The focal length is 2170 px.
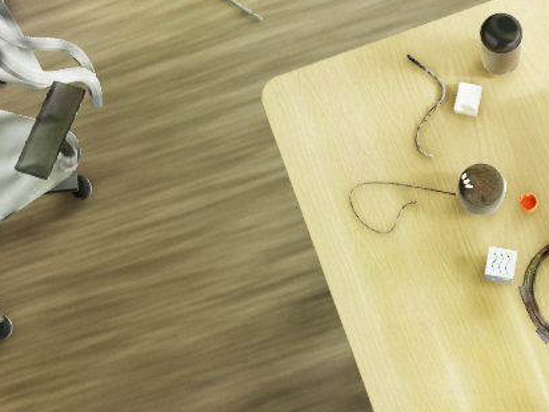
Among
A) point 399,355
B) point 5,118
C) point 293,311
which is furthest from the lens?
point 293,311

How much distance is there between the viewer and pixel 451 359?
425.7 centimetres

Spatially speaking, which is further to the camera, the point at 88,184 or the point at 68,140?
the point at 88,184

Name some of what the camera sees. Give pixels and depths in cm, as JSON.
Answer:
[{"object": "dark cylinder", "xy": [501, 35], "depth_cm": 420.0}]

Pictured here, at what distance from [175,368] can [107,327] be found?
18.9cm

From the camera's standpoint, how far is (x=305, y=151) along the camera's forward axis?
4.38 m

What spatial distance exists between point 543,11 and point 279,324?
3.471 feet

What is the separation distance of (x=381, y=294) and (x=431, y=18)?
3.495ft

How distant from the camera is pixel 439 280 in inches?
169.08

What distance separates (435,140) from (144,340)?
1.03m

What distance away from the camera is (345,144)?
14.359 feet

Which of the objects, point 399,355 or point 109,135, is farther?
point 109,135

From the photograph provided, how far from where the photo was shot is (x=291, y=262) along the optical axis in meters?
5.05

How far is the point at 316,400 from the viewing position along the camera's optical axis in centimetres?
497.1

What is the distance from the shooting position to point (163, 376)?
501.9 cm

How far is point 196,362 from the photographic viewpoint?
5019 mm

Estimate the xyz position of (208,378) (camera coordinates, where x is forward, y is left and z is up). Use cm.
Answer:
(500.8, 15.2, -39.7)

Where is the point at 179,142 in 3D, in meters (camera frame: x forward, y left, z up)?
(5.143, 0.226, 0.152)
